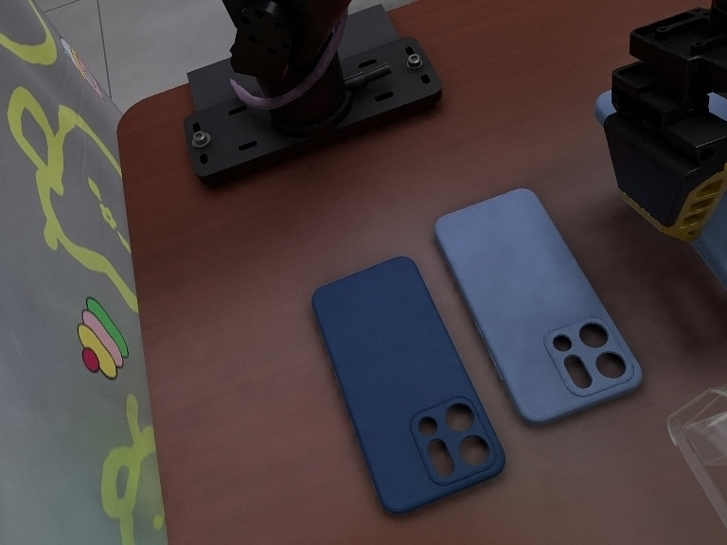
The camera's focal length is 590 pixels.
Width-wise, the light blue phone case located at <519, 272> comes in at 7.4 cm.
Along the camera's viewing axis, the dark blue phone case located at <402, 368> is 35.4 cm out.
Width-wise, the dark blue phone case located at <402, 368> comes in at 7.3 cm.
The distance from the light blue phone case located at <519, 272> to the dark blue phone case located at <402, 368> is 9.6 cm.
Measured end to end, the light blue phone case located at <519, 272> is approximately 14.8 cm.
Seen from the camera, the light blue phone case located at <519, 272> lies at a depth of 37.2 cm.
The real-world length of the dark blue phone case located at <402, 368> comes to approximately 14.8 cm.
